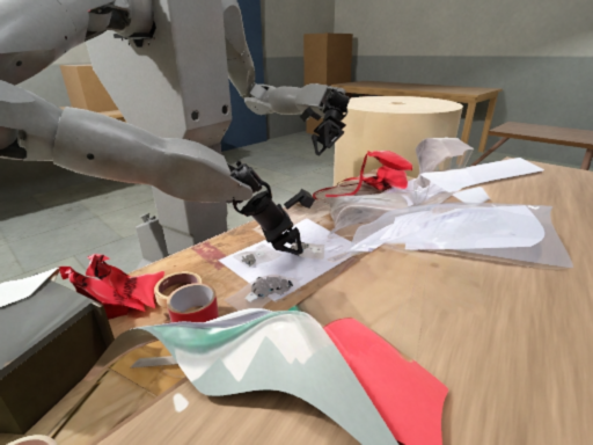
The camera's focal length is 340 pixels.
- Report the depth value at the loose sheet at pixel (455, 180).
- ~86.0 cm
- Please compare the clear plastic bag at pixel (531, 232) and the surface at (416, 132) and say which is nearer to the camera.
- the clear plastic bag at pixel (531, 232)
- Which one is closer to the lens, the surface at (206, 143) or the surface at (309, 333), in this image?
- the surface at (309, 333)
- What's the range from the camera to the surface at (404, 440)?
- ~29.1 cm
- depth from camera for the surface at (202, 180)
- ~63.1 cm
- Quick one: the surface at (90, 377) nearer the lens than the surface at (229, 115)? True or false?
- true
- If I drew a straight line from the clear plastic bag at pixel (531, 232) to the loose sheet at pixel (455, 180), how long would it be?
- ~32.1 cm
